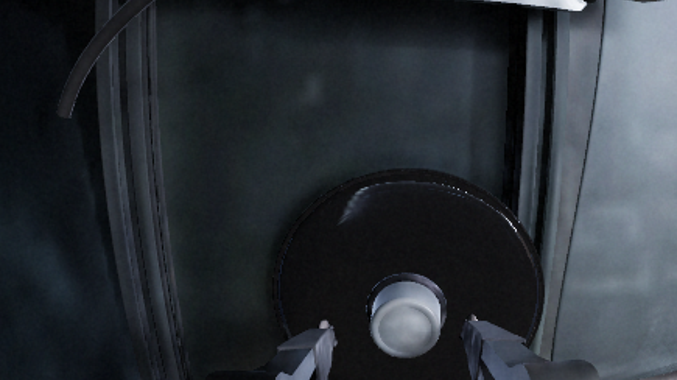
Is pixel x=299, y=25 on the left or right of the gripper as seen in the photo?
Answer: Left, judging by the image.
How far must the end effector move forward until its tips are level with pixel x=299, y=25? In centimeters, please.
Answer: 2.4 centimeters from the fingertips.
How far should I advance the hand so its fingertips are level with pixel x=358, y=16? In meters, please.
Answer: Around 0.028 meters to go.
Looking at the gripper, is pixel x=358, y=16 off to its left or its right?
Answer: Pretty sure it's left.
